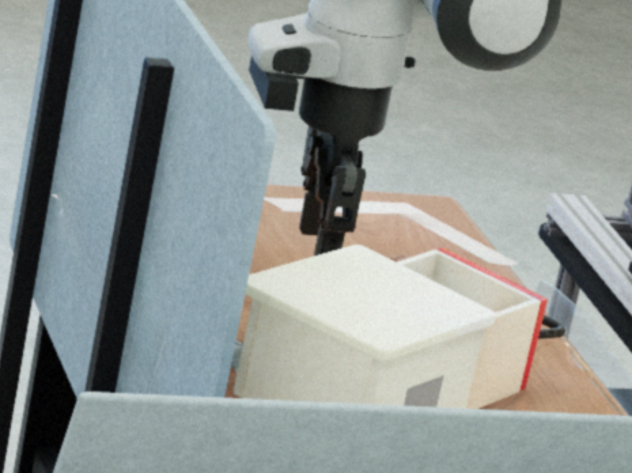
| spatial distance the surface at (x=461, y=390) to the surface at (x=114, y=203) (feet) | 1.1 |
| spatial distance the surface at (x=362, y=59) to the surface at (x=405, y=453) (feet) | 1.5 |
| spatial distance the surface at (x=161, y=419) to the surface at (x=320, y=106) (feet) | 1.7 |
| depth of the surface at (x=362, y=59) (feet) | 7.6 |
